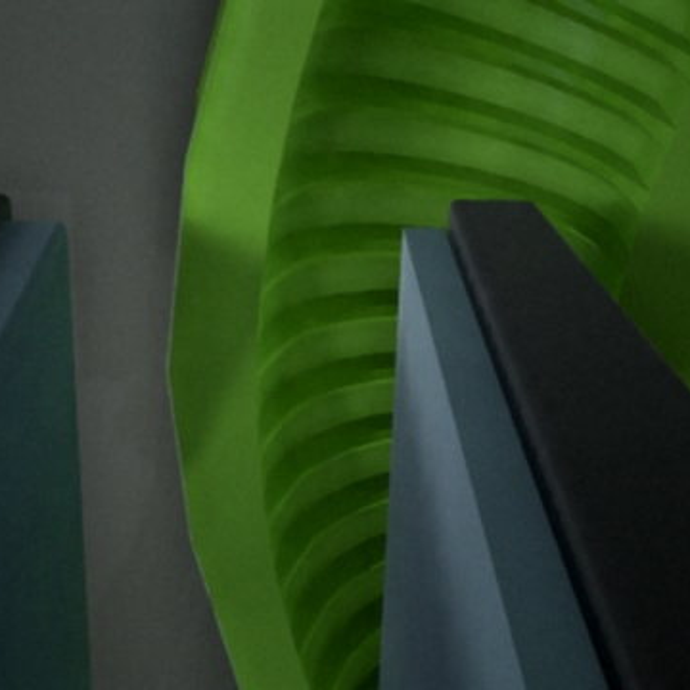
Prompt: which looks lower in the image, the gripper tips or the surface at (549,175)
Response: the gripper tips

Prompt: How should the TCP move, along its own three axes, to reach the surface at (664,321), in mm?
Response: 24 millimetres right / 7 millimetres up / 5 millimetres forward

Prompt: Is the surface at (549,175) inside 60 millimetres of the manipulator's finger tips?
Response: yep

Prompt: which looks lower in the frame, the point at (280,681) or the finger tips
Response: the point at (280,681)

